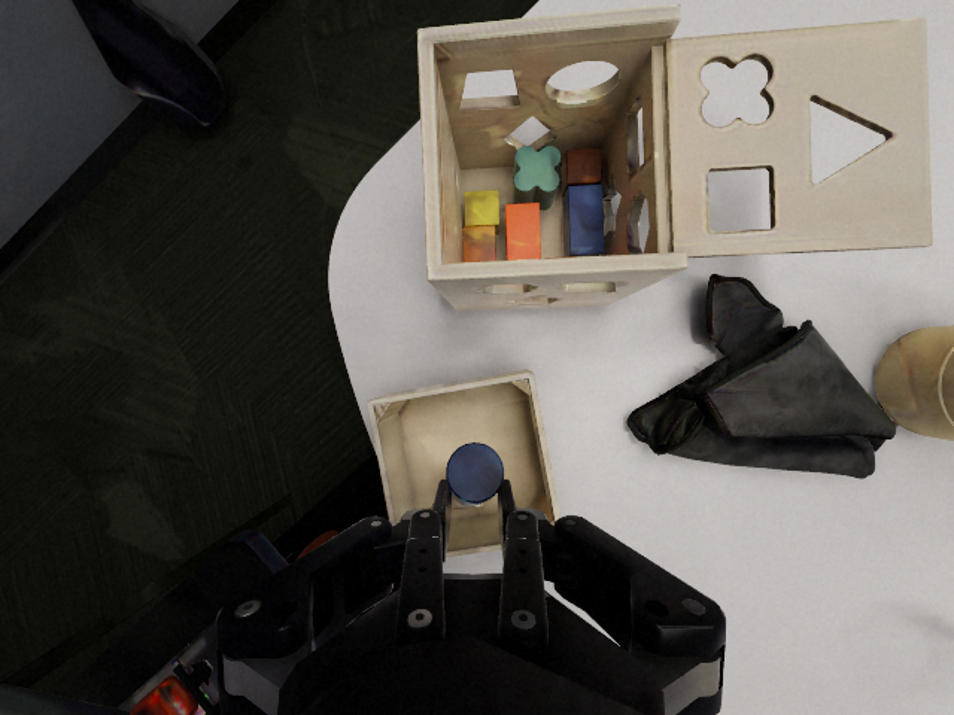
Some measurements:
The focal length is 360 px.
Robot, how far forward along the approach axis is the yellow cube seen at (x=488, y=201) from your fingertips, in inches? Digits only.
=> 5
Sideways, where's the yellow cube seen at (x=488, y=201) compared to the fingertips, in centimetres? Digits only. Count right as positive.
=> +1
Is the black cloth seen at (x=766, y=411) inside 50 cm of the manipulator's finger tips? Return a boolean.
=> true
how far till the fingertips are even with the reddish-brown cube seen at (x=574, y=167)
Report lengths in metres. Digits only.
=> 0.13
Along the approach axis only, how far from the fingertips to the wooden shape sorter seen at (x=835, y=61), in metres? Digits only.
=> 0.02
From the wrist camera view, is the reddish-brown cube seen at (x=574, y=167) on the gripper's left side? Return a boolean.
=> false
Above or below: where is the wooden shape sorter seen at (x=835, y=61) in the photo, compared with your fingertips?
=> above
